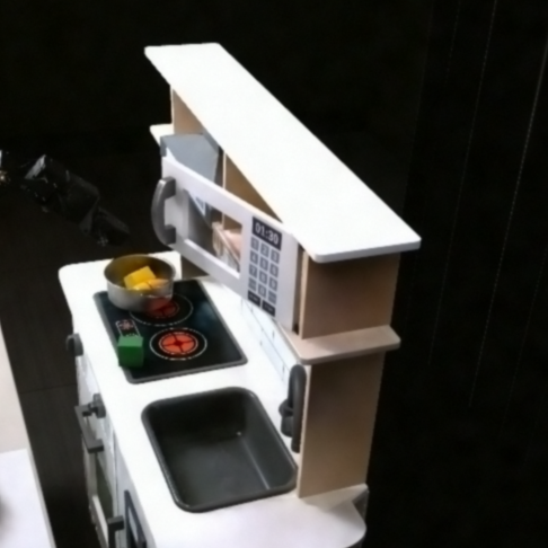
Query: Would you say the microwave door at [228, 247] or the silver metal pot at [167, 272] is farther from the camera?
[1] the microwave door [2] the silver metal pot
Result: 2
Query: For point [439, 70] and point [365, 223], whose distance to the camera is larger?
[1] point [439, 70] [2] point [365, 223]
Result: 1
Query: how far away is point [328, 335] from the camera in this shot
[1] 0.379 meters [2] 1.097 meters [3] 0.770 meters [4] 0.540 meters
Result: 2
